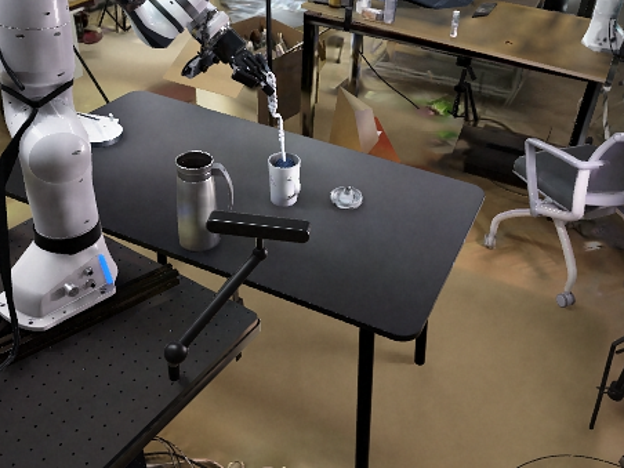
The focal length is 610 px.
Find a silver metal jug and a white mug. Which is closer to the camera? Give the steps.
Silver metal jug: at (202, 189), depth: about 139.0 cm
White mug: at (279, 196), depth: about 164.8 cm
Comparison: 139.0 < 164.8
Closer: silver metal jug
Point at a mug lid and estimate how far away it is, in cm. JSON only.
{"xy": [349, 193], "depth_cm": 172.3}
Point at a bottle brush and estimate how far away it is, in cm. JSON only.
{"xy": [289, 163], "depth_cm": 162.8}
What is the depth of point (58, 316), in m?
1.137
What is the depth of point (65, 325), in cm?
115.5
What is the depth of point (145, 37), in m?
1.320
